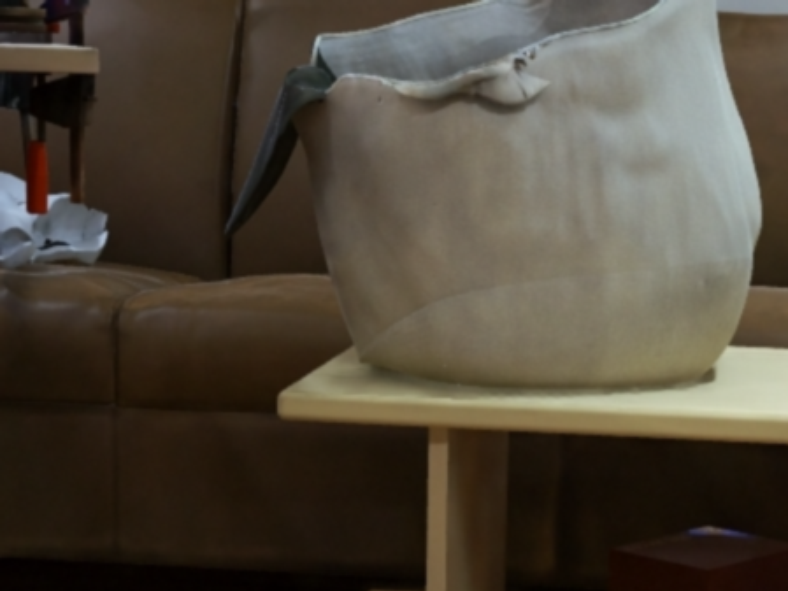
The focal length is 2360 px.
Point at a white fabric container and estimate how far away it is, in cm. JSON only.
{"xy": [495, 258], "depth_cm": 233.0}
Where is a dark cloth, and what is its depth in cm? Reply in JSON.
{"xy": [269, 167], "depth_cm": 246.9}
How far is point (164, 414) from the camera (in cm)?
304.1
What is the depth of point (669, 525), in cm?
301.8
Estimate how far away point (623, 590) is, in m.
2.76
